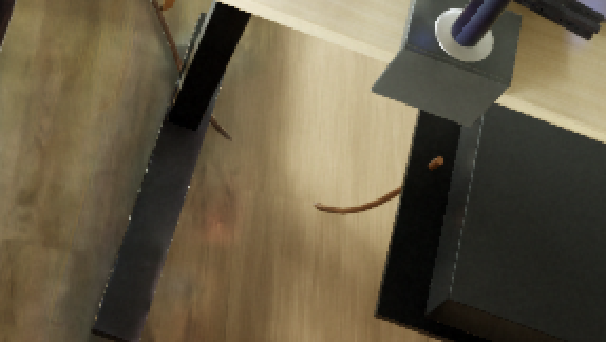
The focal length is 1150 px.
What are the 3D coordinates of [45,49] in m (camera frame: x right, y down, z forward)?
(-0.485, -0.229, 2.138)

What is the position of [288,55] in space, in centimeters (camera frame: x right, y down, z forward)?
(-3.0, -22.8, 229.3)

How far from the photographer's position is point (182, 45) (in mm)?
2231

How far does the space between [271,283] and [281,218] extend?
0.13 metres

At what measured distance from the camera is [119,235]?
2.03 m

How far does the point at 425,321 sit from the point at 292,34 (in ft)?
2.57

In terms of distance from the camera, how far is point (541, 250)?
174.9cm

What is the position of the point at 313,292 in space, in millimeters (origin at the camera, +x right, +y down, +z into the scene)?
(18, 219, 2097)

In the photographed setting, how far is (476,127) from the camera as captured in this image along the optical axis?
1829mm

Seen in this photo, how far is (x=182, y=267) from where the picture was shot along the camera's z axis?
6.696 feet

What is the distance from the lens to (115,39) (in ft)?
7.19

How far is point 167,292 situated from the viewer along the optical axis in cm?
201.3

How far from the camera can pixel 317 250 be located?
2.13m

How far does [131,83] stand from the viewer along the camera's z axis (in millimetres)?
2163
